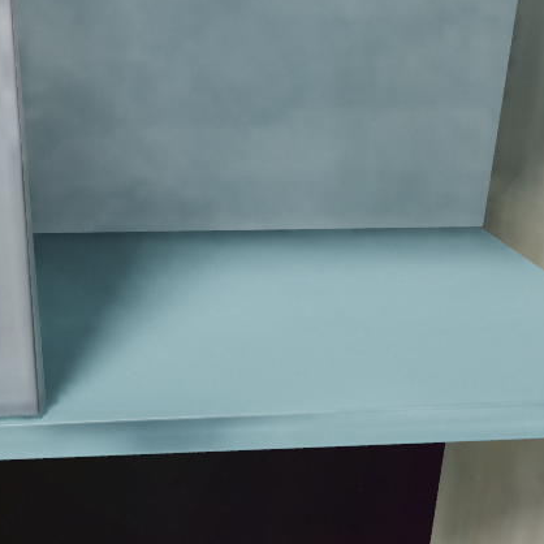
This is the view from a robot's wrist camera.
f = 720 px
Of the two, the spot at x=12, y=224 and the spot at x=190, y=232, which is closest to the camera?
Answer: the spot at x=12, y=224
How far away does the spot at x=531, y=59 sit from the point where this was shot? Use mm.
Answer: approximately 237 millimeters
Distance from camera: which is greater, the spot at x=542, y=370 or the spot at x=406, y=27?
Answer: the spot at x=406, y=27
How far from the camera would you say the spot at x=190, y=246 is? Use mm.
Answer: approximately 240 millimeters
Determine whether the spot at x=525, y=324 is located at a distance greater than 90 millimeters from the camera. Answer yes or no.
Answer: yes
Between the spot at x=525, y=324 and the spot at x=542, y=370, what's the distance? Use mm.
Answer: approximately 25 millimeters
